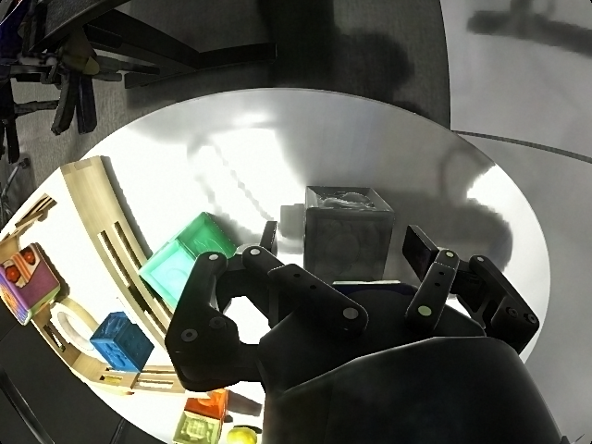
> Along the camera's optical axis, how much farther is the spot at (x=560, y=234) than the spot at (x=388, y=176)?
a. 23.3 inches
b. 12.1 inches
c. 3.3 inches
d. 6.3 inches
d
> How far is the spot at (x=518, y=47) away from the colourful number cube at (x=20, y=287)?
a. 88.7 inches
b. 42.1 inches
c. 394.2 inches
d. 187.0 inches
b
> Guess how far the spot at (x=202, y=37) is from the lens.
a. 28.6 inches
b. 55.4 inches
c. 14.8 inches
a
> Based on this photo, what's the distance between the spot at (x=401, y=154) and the spot at (x=560, y=234)?
a. 11.2 inches
b. 21.3 inches
b
